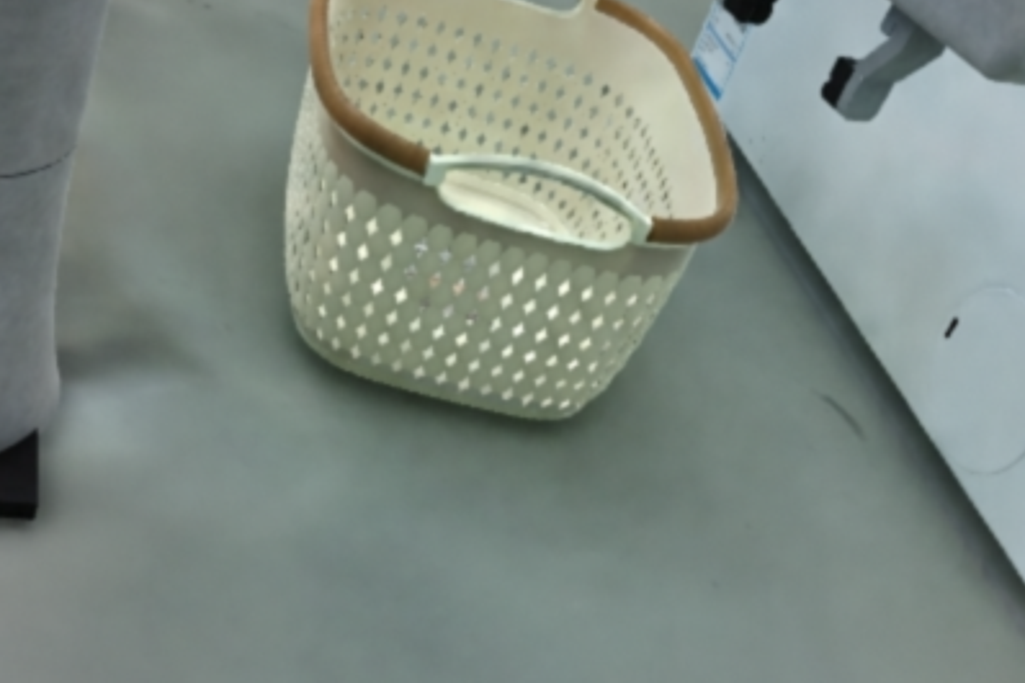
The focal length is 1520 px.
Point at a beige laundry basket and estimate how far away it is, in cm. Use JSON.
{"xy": [459, 305], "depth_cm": 76.5}
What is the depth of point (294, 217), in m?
0.800
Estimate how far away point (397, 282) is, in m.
0.757
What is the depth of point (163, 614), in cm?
63.5
